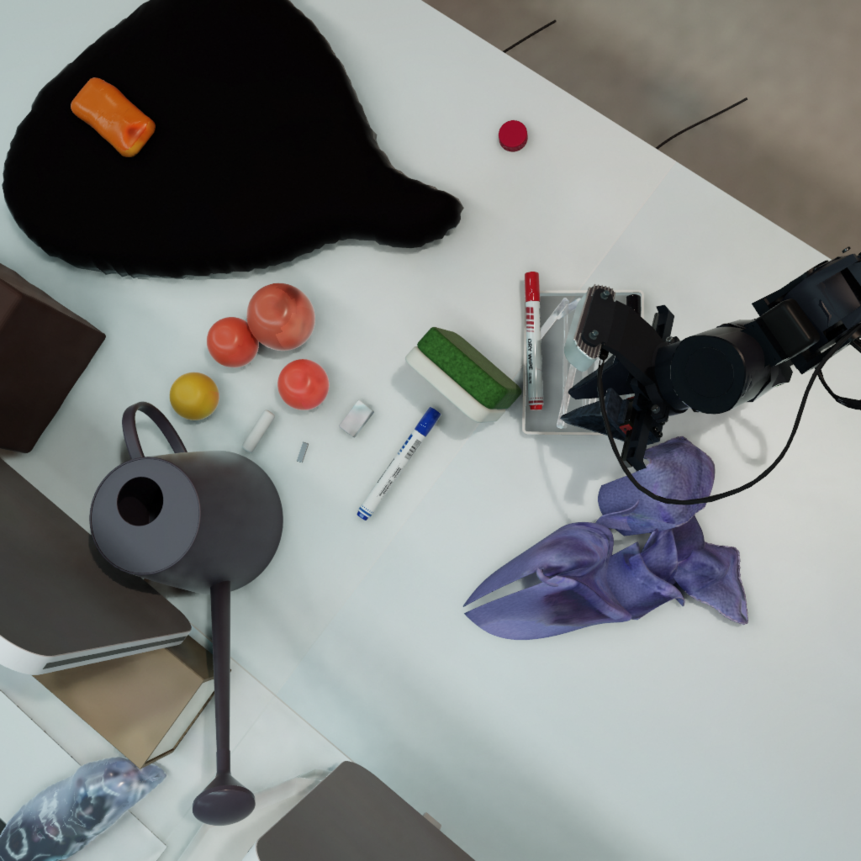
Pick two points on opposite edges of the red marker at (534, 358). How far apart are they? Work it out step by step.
Real span: about 14.2 cm
Edge pixels: (531, 271), (536, 410)
Span in pixels = sqrt((536 - 531)^2 + (410 - 271)^2) = 139 px
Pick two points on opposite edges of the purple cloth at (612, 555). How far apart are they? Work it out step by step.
Real span: about 22.5 cm
Edge pixels: (507, 563), (734, 546)
Span in pixels = sqrt((734 - 507)^2 + (563 - 546)^2) = 228 px
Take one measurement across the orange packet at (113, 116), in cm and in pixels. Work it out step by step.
Real span: about 4.7 cm
Edge pixels: (99, 133), (127, 100)
Span in pixels = sqrt((127 - 99)^2 + (133 - 100)^2) = 43 px
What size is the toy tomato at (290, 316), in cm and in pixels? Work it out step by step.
Real span: about 7.1 cm
Edge pixels: (246, 316), (315, 316)
Span in pixels = 315 - 246 = 69 px
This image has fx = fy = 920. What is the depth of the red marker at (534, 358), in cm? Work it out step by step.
Depth = focal length * real span / span in pixels = 920 * 14.2 / 139 = 94.0 cm
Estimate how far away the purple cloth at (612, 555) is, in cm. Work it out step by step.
Depth = focal length * real span / span in pixels = 920 * 22.5 / 228 = 90.8 cm
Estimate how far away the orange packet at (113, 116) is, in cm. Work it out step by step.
Depth = focal length * real span / span in pixels = 920 * 4.7 / 43 = 100.6 cm
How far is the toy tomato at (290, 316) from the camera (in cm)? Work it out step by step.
Depth = focal length * real span / span in pixels = 920 * 7.1 / 69 = 94.7 cm
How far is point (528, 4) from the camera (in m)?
1.816
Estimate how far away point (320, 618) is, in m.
0.965
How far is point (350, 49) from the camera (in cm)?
104.5
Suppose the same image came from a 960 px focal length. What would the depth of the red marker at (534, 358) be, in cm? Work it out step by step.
Depth = focal length * real span / span in pixels = 960 * 14.2 / 139 = 98.1 cm
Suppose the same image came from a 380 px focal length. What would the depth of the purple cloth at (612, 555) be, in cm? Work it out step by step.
Depth = focal length * real span / span in pixels = 380 * 22.5 / 228 = 37.5 cm
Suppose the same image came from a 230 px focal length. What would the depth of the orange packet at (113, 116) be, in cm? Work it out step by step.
Depth = focal length * real span / span in pixels = 230 * 4.7 / 43 = 25.1 cm
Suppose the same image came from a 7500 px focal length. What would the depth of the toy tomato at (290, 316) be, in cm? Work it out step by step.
Depth = focal length * real span / span in pixels = 7500 * 7.1 / 69 = 771.7 cm
